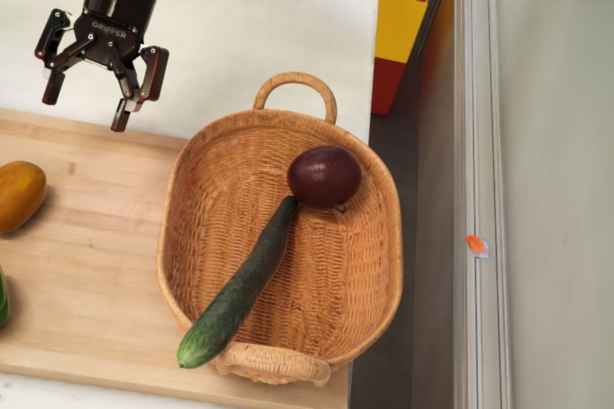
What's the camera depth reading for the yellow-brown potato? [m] 1.175 m
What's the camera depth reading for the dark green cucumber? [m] 1.133 m
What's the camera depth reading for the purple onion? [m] 1.230 m
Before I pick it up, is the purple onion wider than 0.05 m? Yes
